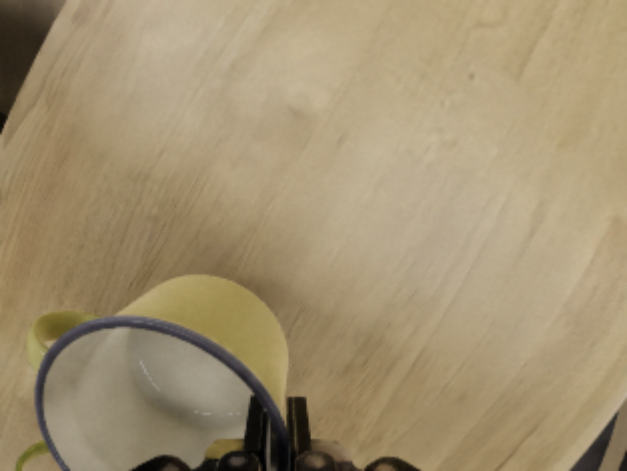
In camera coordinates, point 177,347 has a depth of 20.9 centimetres.
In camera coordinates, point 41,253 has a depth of 25.9 centimetres.
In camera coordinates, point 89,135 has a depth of 24.4 centimetres.
